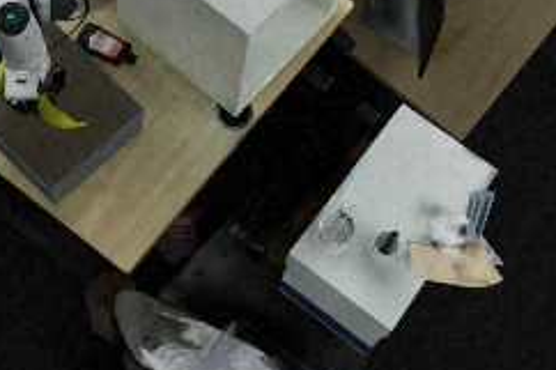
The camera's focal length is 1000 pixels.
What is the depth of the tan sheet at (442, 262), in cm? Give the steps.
Physical size ~ 18.9 cm
Opposite edges: (414, 262), (493, 264)
Apparent size = sqrt((493 - 414)**2 + (264 - 262)**2) = 79 px
Distance from the camera = focal length * physical size / apparent size = 1000 * 18.9 / 79 = 239.2 cm
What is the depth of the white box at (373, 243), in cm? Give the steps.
Physical size ~ 57.9 cm
Opposite edges: (319, 321), (449, 135)
Apparent size = sqrt((449 - 319)**2 + (321 - 135)**2) = 227 px
Distance from the camera = focal length * physical size / apparent size = 1000 * 57.9 / 227 = 255.1 cm
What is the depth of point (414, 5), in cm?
297.8
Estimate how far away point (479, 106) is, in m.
2.859
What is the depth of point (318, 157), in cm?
302.2
